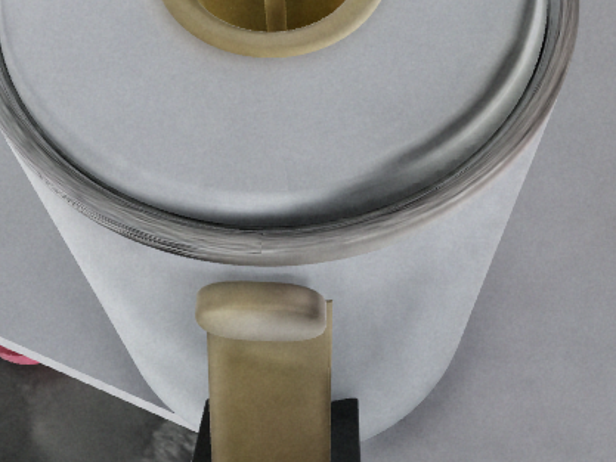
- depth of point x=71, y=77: 13 centimetres
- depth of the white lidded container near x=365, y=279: 13 centimetres
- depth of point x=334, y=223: 12 centimetres
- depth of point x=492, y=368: 24 centimetres
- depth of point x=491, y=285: 25 centimetres
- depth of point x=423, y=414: 24 centimetres
